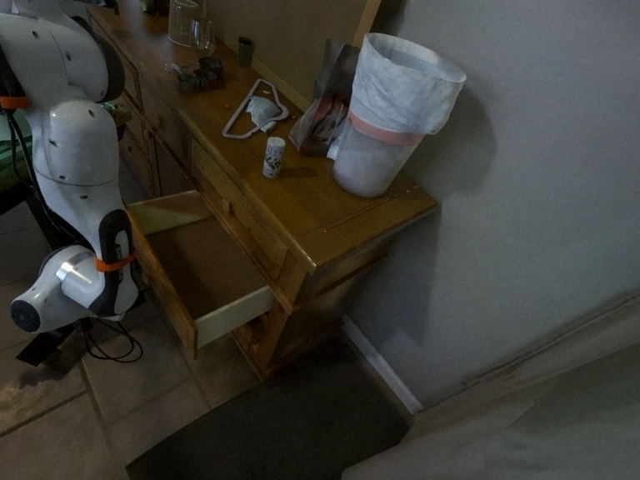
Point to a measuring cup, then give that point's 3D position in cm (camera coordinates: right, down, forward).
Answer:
[209, 84], at (-34.9, -49.2, 97.1)

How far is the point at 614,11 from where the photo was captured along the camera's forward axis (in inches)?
21.76

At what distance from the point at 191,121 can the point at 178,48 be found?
0.50 meters

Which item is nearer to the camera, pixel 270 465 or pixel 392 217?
pixel 392 217

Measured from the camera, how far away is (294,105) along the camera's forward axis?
42.44 inches

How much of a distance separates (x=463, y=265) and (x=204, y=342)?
0.82 metres

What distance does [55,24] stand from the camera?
1.430 ft

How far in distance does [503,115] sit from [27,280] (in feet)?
5.94

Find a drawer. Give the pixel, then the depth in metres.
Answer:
[160, 108], 1.094 metres

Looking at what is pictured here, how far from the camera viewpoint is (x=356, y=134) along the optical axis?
28.09 inches

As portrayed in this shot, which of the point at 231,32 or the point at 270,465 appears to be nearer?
the point at 270,465

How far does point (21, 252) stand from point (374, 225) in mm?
1570

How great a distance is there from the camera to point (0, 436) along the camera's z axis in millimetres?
958

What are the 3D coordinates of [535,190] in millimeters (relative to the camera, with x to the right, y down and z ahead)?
(516, -119, 735)

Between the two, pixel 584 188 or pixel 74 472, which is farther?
pixel 74 472

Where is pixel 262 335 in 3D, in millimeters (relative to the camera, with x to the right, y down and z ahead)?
(-207, 346, 1112)

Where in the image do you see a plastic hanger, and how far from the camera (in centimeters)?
[242, 105], 95.9 centimeters

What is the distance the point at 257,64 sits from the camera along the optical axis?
1162 millimetres

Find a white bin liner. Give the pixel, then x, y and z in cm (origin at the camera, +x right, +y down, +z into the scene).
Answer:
(402, 88), at (15.9, -29.1, 59.0)

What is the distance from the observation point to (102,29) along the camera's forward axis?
131.4cm

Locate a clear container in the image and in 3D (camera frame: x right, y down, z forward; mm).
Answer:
(199, 38), at (-422, -705, 1074)

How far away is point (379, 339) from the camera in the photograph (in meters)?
1.36
